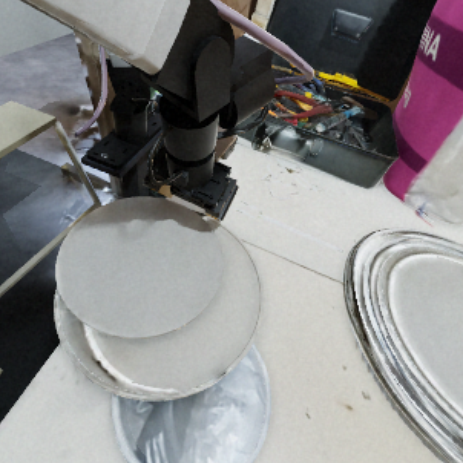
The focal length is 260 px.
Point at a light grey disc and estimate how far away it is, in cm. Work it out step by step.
Location: (115, 287)
Edge pixels: (55, 267), (223, 267)
Size in the image = 223 − 55 = 168 px
Real size ≈ 20.8 cm
Distance = focal length × real size ÷ size in the image = 260 × 20.8 ÷ 168 = 32.2 cm
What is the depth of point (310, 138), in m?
0.538
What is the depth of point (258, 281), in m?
0.366
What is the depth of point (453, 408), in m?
0.285
